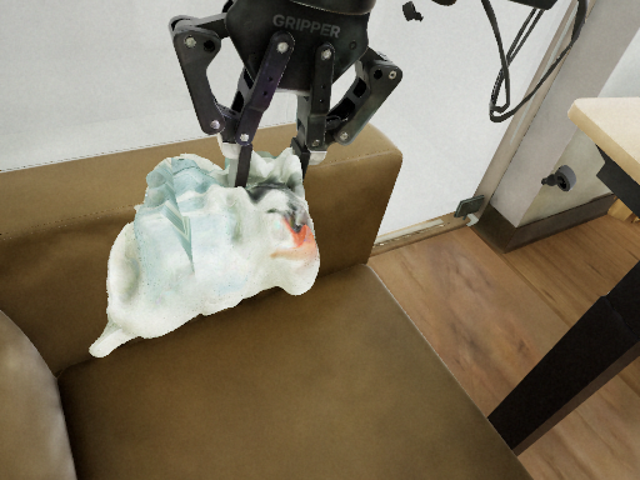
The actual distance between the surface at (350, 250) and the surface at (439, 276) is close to 0.77 metres.
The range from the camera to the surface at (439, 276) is 1.50 metres.
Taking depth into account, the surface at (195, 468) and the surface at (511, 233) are 1.29 metres apart.
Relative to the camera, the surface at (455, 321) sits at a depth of 1.39 metres.
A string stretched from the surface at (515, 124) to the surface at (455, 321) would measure 0.62 metres.
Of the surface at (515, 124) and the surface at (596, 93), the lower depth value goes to the surface at (596, 93).
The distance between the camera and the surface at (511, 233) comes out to 1.57 metres.
